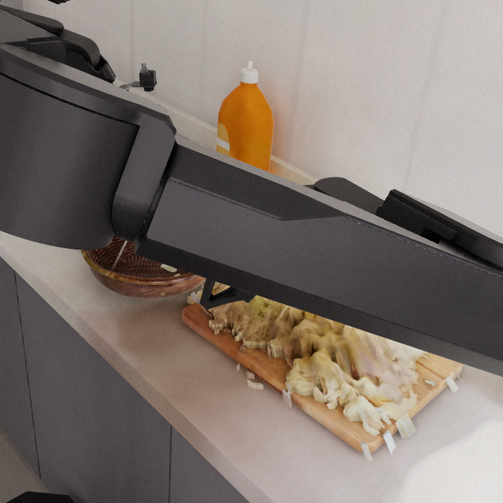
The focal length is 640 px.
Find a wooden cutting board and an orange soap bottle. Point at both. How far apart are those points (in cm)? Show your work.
Wooden cutting board: at (269, 373), depth ≈ 87.2 cm
Orange soap bottle: at (252, 123), depth ≈ 130.7 cm
Gap in the image plane ≈ 42.6 cm
Depth gap = 130.7 - 87.2 = 43.5 cm
Distance = √(gap in the image plane² + depth gap²) = √(42.6² + 43.5²) = 60.9 cm
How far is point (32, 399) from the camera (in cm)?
139.1
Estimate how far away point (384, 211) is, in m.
0.621
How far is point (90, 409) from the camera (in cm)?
114.8
